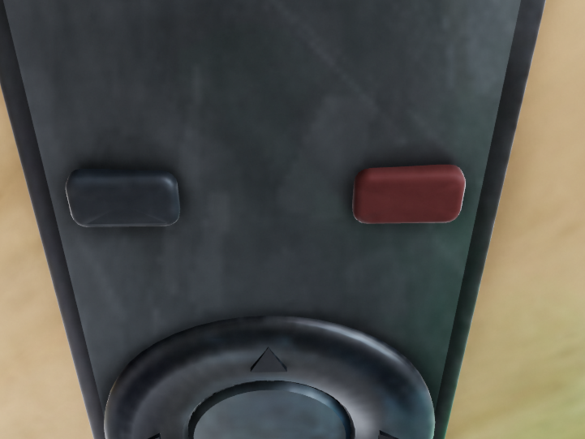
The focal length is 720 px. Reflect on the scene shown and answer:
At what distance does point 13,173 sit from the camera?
95 mm

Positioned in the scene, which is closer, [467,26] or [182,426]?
[467,26]

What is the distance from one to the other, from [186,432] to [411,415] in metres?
0.022

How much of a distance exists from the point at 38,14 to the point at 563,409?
0.350 ft

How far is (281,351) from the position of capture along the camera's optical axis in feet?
0.199

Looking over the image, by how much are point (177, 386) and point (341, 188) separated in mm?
24

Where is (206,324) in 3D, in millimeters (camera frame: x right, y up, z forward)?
(-7, -9, 60)

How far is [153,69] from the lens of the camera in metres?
0.047

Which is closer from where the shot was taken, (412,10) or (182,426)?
(412,10)

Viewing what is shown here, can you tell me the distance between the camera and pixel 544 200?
0.325ft

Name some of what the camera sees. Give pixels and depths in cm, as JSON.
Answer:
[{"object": "black remote control", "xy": [301, 76], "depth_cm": 4.7}]

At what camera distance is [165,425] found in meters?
0.067

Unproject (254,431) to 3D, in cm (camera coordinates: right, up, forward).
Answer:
(-0.4, -2.0, 6.8)

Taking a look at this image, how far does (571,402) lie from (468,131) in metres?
0.085

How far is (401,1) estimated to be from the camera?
4.5 cm

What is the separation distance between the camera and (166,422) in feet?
0.218

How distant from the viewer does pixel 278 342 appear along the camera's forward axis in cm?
6.0
